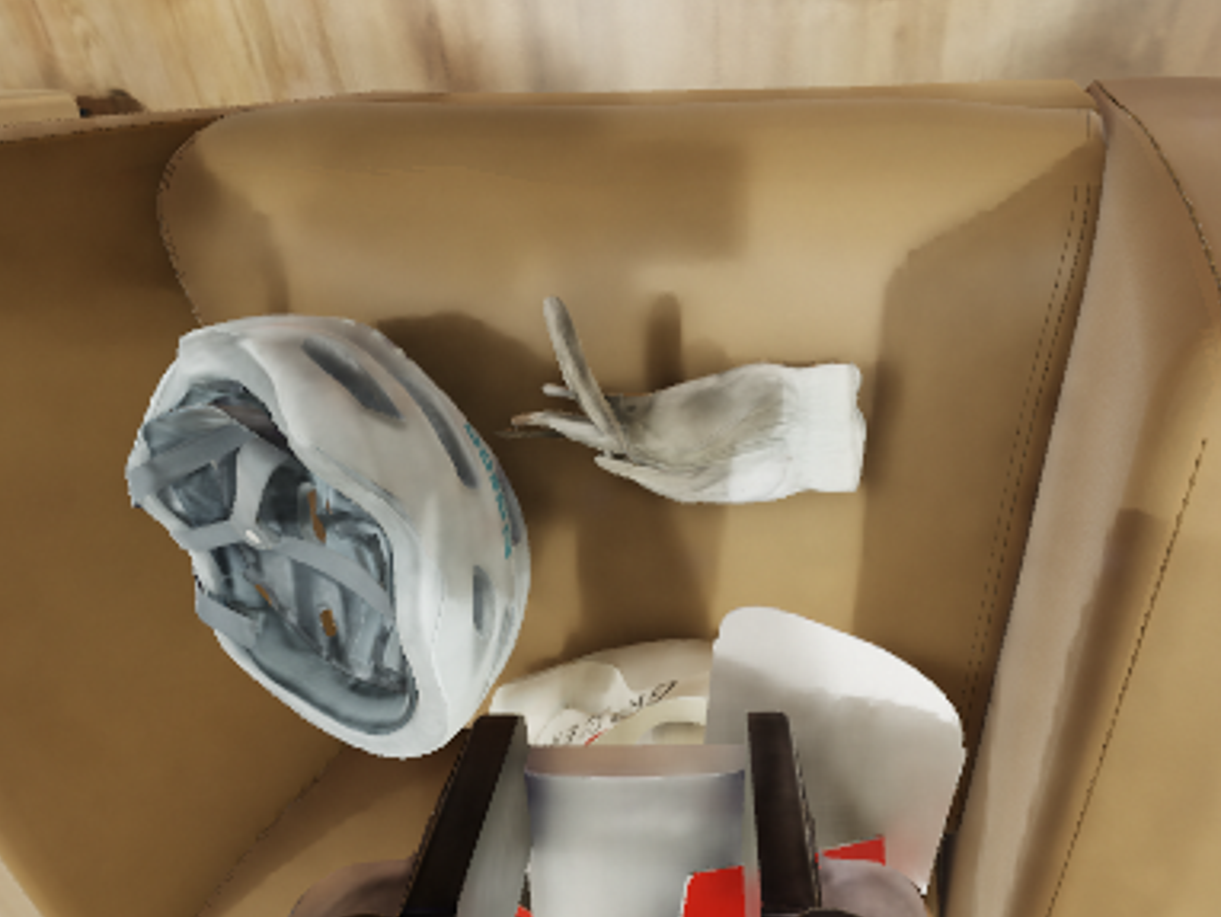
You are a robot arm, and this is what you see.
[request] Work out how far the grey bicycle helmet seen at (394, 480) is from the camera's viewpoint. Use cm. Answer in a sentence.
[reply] I'd say 37.3 cm.
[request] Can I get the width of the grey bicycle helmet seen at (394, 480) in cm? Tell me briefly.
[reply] Somewhere near 22.2 cm.
